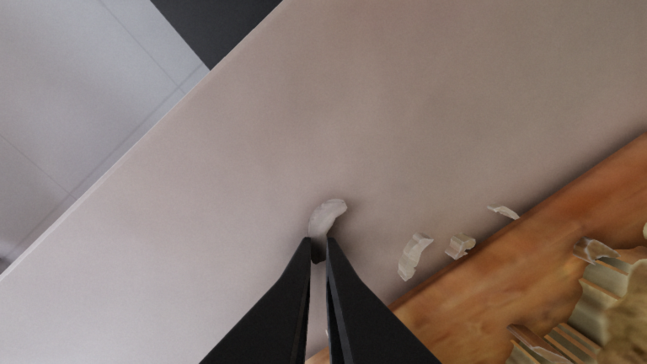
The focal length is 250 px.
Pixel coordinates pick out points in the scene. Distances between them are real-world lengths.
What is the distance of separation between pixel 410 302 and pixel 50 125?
1259 millimetres

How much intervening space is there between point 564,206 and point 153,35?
3.401 feet

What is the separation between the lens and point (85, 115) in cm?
85.8

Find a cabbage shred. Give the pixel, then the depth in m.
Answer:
[320, 214], 0.100 m

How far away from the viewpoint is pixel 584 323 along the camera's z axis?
0.309ft

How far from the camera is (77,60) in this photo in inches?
31.77

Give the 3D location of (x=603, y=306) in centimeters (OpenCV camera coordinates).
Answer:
(9.8, 4.4, 8.9)

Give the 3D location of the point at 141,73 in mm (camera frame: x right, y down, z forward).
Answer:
(-590, -350, 819)

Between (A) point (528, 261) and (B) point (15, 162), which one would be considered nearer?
(A) point (528, 261)

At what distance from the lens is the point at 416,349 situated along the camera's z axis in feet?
0.160

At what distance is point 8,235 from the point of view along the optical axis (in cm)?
99.4

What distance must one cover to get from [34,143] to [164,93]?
0.513 meters

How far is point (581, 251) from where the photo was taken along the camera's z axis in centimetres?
8.8

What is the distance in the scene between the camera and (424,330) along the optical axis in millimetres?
102

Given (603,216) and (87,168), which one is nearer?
(603,216)

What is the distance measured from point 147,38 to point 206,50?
387 mm

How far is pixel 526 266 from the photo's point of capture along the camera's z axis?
93mm
